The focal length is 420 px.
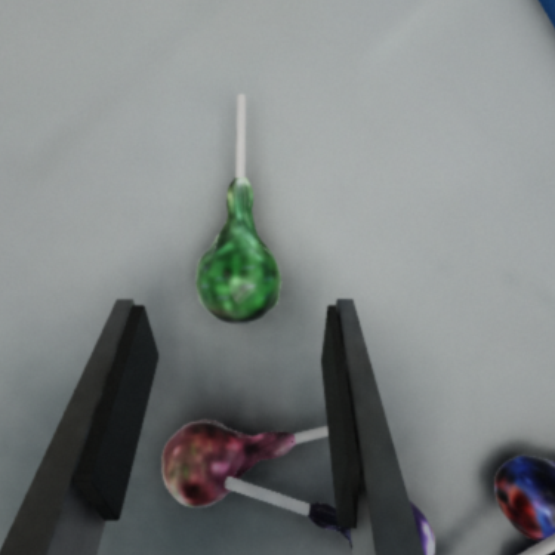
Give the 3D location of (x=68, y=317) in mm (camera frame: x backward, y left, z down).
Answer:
(-162, 79, 14)

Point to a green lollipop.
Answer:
(237, 261)

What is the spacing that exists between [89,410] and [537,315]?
0.515 ft

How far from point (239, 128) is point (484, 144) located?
0.297 feet

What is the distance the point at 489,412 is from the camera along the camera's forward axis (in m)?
0.171

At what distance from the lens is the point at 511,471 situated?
161 millimetres

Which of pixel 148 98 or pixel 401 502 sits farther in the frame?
pixel 148 98

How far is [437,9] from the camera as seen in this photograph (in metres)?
0.142

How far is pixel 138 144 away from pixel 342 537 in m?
0.171

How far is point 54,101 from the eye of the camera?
0.146 metres

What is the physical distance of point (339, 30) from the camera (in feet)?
0.469

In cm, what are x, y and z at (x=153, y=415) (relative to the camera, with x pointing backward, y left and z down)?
(-16.9, 4.8, 5.1)

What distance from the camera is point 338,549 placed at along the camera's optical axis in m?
0.181

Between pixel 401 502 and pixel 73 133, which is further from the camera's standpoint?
pixel 73 133

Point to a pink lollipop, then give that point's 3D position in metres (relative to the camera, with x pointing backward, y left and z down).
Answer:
(187, 480), at (-0.144, 0.029, 0.064)

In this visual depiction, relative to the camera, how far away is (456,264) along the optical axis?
160 millimetres

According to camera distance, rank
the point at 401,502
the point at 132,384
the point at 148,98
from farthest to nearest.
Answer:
the point at 148,98 > the point at 132,384 > the point at 401,502

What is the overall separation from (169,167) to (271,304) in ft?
0.206

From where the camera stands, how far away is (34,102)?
0.146 meters
